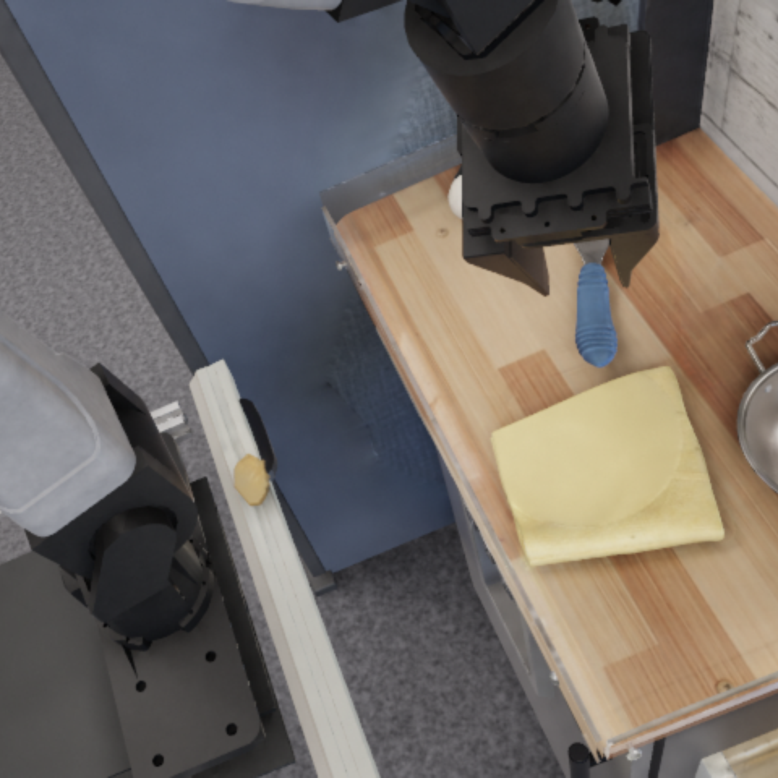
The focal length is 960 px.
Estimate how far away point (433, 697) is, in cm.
107.8
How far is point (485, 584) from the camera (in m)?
0.81
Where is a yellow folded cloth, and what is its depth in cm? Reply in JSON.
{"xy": [655, 483], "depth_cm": 50.5}
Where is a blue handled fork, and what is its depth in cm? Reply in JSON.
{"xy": [598, 331], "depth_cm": 56.1}
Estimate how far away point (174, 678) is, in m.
0.50
